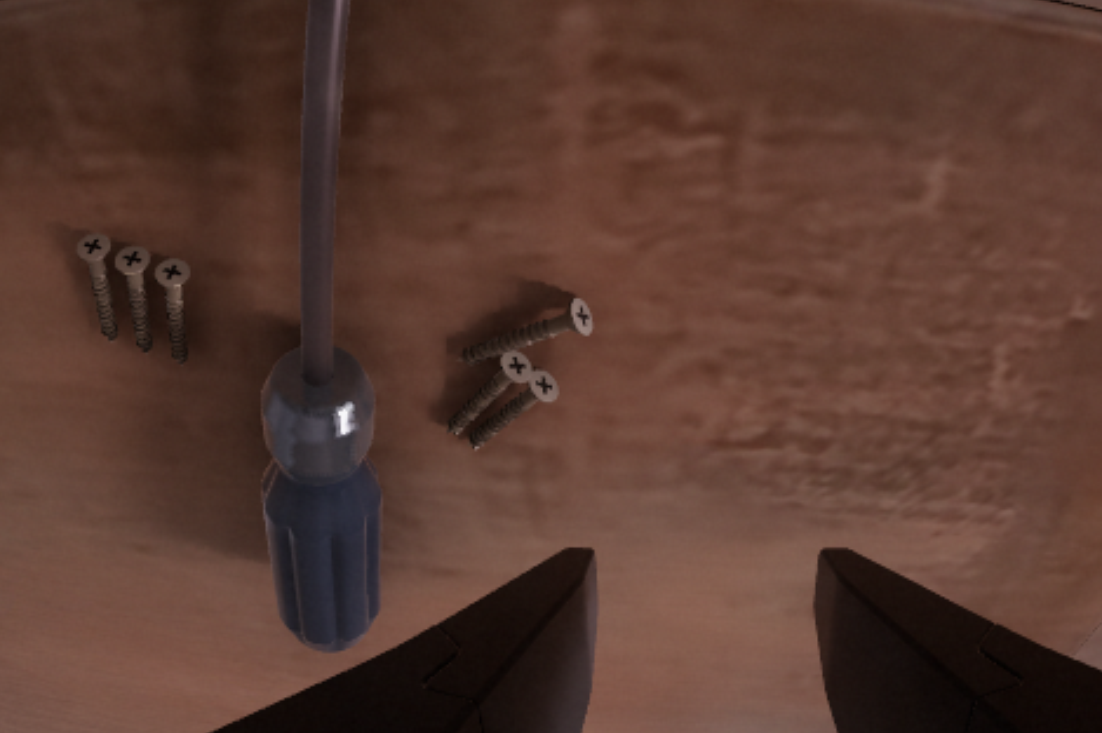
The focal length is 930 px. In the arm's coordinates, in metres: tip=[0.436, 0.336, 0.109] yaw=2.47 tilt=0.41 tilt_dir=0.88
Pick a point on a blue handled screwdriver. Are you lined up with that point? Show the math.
Blue handled screwdriver: pixel (318, 428)
Where the gripper would land: (703, 279)
Error right in the picture ≈ -0.070 m
Error up in the picture ≈ -0.015 m
Picture right, in the arm's axes = (cos(yaw), sin(yaw)) = (cos(2.47), sin(2.47)) = (-0.783, 0.622)
Picture up, in the arm's axes = (-sin(yaw), cos(yaw)) = (-0.622, -0.783)
Move = error right × picture right + error up × picture up = -0.070 × (-0.783, 0.622) + (-0.015) × (-0.622, -0.783) = (0.064, -0.032) m
Goal = tip + move = (0.436, 0.336) + (0.064, -0.032) = (0.500, 0.304) m
Length of the move = √(0.064² + (-0.032)²) = 0.072 m
Lined up (within 0.02 m)? 0.072 ≥ 0.02, so no
